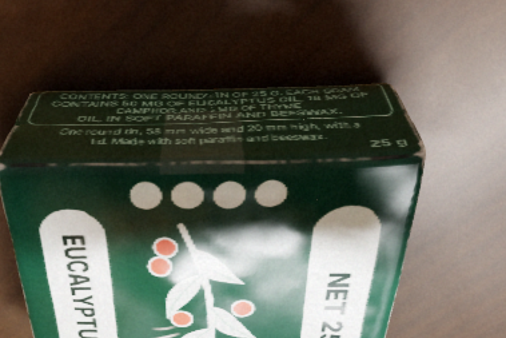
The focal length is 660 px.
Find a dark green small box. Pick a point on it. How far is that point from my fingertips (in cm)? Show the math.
Where the fingertips would meet: pixel (221, 329), depth ~ 10.2 cm
Dark green small box: pixel (158, 227), depth ~ 9.9 cm
Forward = object depth - fingertip depth = 9.9 - 10.2 = -0.3 cm
Right of the fingertips ~ -1.0 cm
Down from the fingertips ~ -1.6 cm
Total distance = sqrt(forward**2 + right**2 + down**2) = sqrt((-0.3)**2 + (-1.0)**2 + (-1.6)**2) = 1.9 cm
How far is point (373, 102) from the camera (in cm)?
10.5
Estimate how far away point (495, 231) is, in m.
0.130
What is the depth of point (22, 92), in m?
0.115
